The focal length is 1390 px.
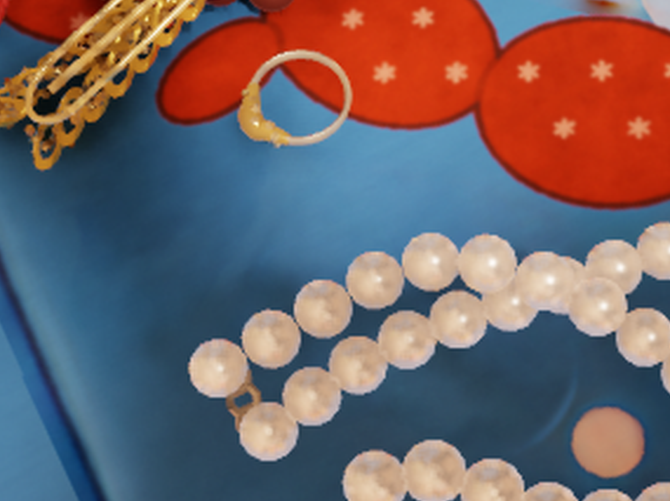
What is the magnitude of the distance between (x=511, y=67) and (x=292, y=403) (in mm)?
133

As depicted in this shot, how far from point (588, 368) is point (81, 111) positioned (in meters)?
0.118

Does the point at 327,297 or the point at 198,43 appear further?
the point at 198,43

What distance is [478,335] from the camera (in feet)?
0.587

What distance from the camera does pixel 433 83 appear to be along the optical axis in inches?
11.45

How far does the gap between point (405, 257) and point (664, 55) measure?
0.417ft

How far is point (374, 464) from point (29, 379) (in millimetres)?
137

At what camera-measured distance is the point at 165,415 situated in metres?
0.273

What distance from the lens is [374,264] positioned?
179 mm

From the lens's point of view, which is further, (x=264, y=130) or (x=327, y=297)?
(x=264, y=130)

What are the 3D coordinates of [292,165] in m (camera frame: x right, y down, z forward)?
(-0.009, -0.017, 0.289)

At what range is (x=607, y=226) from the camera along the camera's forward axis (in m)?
0.273

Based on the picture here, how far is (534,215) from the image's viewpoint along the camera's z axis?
0.907 ft

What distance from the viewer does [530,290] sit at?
173 millimetres

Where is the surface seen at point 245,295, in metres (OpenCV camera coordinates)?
(-0.018, 0.009, 0.280)

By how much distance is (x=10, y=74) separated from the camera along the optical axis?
30.7 cm
